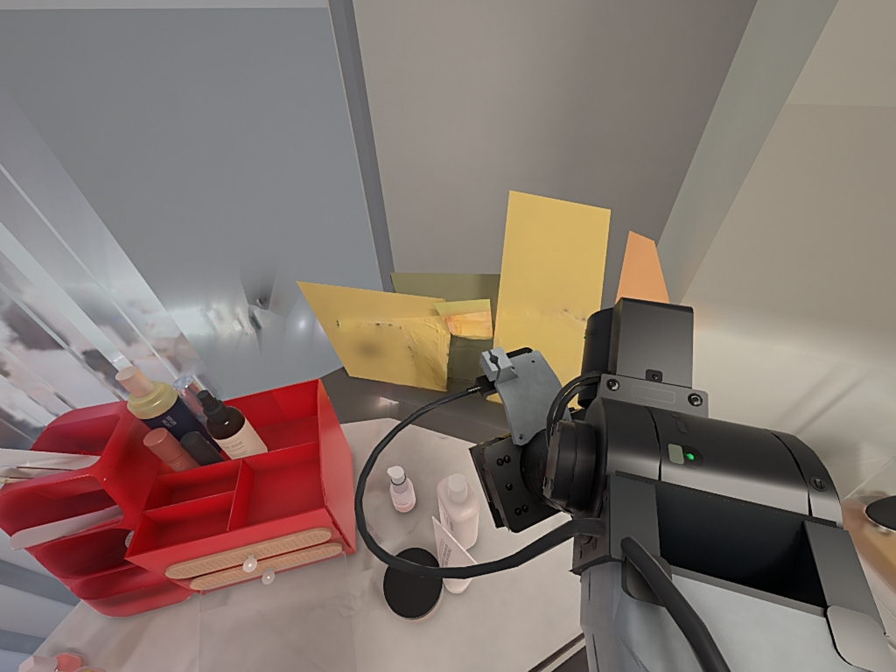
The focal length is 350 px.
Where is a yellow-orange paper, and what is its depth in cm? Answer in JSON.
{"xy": [471, 318], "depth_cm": 83.1}
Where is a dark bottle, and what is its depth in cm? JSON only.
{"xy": [239, 437], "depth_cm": 45.8}
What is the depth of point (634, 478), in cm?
11.4
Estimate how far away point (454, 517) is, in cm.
45.8
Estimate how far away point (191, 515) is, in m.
0.455
